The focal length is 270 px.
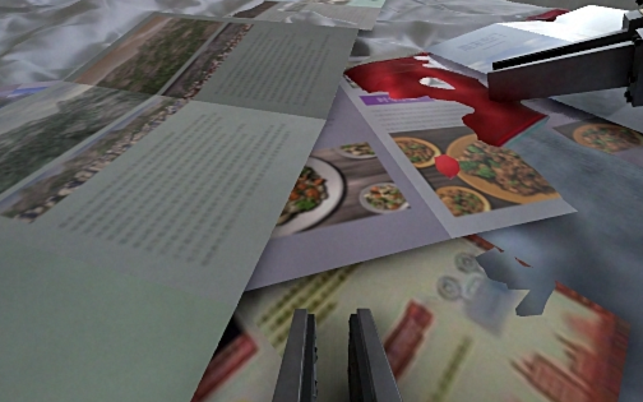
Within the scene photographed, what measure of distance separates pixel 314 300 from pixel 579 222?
0.133m

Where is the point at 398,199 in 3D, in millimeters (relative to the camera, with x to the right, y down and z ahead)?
(38, -2, 131)

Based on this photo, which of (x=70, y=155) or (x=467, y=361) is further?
(x=70, y=155)

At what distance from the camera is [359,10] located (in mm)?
399

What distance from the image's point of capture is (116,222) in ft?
0.383

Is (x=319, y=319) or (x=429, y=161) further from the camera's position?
(x=429, y=161)

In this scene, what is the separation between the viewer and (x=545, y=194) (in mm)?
140

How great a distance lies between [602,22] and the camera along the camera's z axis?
13.84 inches

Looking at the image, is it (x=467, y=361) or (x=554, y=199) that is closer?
(x=467, y=361)

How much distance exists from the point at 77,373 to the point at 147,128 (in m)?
0.133

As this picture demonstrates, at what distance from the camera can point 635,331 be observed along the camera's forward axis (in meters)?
0.099

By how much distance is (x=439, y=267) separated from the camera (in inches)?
4.48

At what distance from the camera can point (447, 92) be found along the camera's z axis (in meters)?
0.219

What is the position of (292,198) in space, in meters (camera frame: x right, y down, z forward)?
(-0.014, -0.002, 0.131)

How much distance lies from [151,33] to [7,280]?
24.4 cm

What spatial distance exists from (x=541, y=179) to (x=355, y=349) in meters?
0.148

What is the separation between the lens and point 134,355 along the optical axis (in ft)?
0.276
